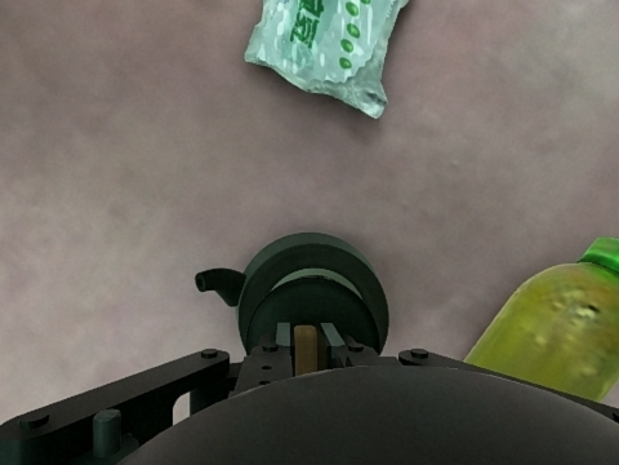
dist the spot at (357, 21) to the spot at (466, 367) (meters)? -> 0.216m
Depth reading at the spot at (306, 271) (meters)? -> 0.207m
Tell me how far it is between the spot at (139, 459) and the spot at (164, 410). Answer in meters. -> 0.070m
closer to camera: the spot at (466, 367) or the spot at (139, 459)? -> the spot at (139, 459)
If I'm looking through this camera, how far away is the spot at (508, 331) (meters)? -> 0.228m
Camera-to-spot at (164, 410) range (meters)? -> 0.089m
